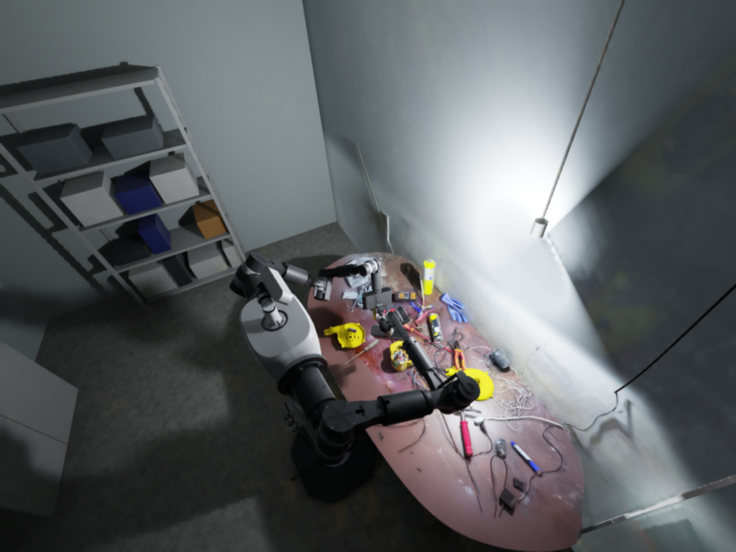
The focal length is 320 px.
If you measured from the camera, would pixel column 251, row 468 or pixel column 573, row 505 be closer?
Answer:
pixel column 573, row 505
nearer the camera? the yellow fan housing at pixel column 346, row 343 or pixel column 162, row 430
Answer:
the yellow fan housing at pixel column 346, row 343
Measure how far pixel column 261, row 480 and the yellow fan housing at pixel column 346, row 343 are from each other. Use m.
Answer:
1.08 m
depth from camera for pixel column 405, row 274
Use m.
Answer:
2.10 m
